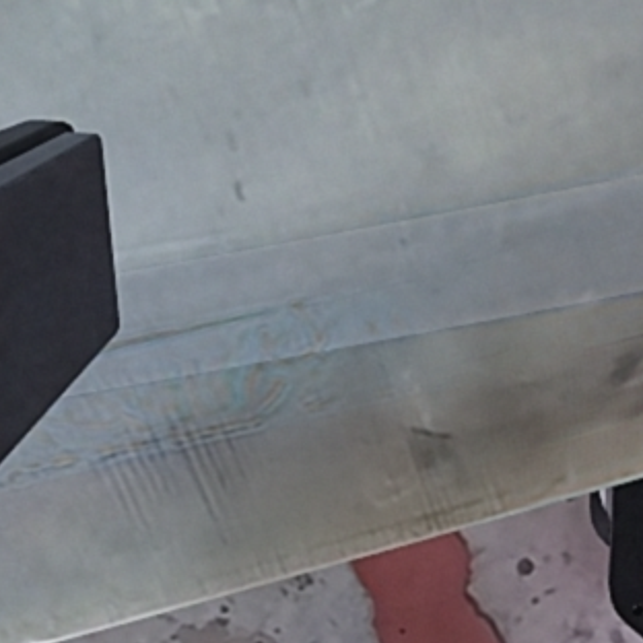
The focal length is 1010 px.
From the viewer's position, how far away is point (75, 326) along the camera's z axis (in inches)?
3.75

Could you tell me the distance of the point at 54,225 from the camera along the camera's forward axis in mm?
90

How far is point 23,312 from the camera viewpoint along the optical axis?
0.085 meters

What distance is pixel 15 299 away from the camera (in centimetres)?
8.3

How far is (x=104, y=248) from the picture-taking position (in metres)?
0.101
